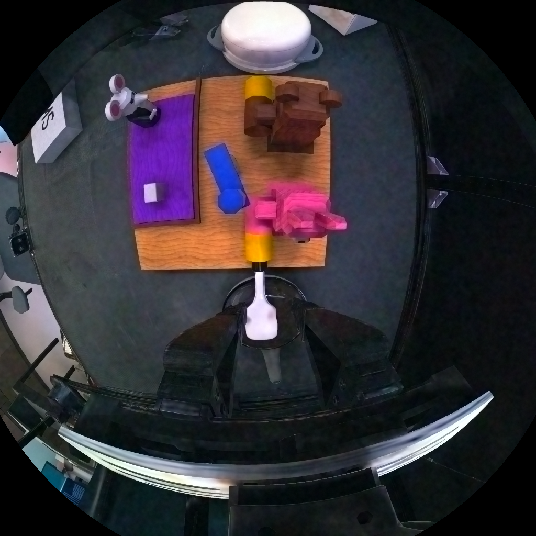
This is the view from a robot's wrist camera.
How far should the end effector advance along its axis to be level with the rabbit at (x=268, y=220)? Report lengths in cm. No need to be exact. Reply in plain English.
Only counting the approach direction, the rabbit at (x=268, y=220) is forward of the fingertip plane by 6 cm.
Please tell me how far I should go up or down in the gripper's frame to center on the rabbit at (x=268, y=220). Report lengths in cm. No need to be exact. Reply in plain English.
The up/down offset of the rabbit at (x=268, y=220) from the tool axis, in the gripper frame, is 5 cm up.
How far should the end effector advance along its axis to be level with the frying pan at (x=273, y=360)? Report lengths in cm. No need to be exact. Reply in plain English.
Only counting the approach direction, the frying pan at (x=273, y=360) is forward of the fingertip plane by 9 cm.
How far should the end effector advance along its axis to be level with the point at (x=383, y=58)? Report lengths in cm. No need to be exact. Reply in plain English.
Only counting the approach direction, the point at (x=383, y=58) is forward of the fingertip plane by 16 cm.
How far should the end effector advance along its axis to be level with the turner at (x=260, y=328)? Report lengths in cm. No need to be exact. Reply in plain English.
Only counting the approach direction, the turner at (x=260, y=328) is forward of the fingertip plane by 7 cm.
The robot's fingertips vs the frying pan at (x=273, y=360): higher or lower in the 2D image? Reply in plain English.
The robot's fingertips are higher in the 2D image.
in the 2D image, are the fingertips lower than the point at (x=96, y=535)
No.
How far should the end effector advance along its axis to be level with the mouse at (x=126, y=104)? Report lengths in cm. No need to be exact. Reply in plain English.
Only counting the approach direction, the mouse at (x=126, y=104) is forward of the fingertip plane by 3 cm.
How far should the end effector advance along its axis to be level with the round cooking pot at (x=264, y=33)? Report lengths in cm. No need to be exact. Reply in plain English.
Only counting the approach direction, the round cooking pot at (x=264, y=33) is forward of the fingertip plane by 9 cm.
